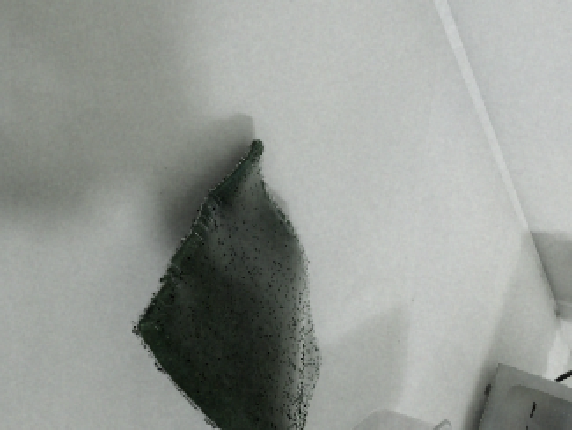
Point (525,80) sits 39 cm from the camera.
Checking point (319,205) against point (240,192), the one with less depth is point (240,192).
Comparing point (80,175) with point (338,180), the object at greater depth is point (338,180).
